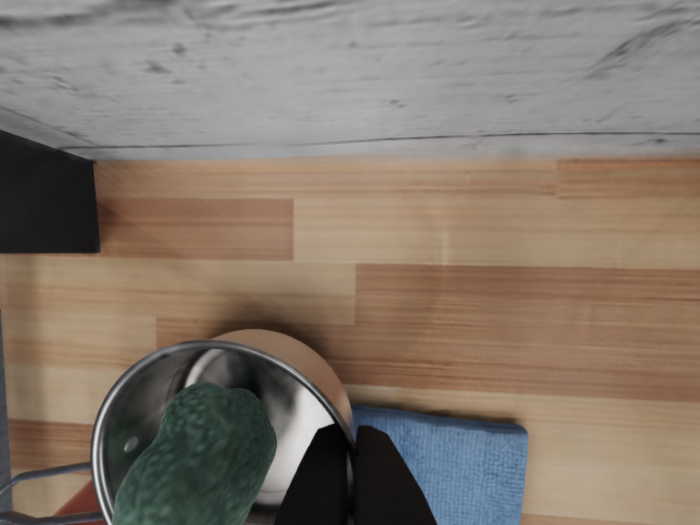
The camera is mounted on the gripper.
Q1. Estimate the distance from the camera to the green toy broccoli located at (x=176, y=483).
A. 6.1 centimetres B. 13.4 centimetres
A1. A

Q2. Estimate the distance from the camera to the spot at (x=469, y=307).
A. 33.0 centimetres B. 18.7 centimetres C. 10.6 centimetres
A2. C

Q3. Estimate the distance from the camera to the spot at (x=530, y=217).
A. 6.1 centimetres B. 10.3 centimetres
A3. B

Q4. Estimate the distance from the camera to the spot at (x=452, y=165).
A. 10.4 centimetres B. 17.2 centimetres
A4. A

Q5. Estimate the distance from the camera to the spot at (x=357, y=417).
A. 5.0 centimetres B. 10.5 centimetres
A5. B

